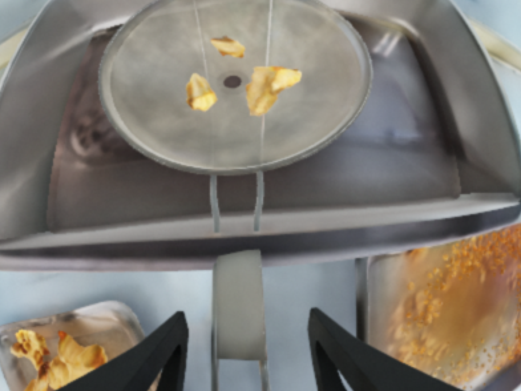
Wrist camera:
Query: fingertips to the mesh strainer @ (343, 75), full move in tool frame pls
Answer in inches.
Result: In the gripper's own frame, the offset from the fingertips to the mesh strainer @ (343, 75) is 3.5 in right, 5.1 in up and 5.7 in forward.
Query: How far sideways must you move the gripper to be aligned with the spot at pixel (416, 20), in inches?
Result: 9.5 in right to line up with the spot at pixel (416, 20).
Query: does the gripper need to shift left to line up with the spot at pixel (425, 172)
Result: no
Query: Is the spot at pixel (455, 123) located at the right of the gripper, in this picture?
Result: yes
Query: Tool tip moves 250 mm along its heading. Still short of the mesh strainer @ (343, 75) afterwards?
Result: no
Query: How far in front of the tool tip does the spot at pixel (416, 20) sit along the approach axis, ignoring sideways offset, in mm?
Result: Close to 227 mm.
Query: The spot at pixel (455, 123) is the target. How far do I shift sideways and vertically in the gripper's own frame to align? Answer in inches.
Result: The sideways and vertical offset from the gripper's axis to the spot at pixel (455, 123) is 9.7 in right and 4.1 in up.
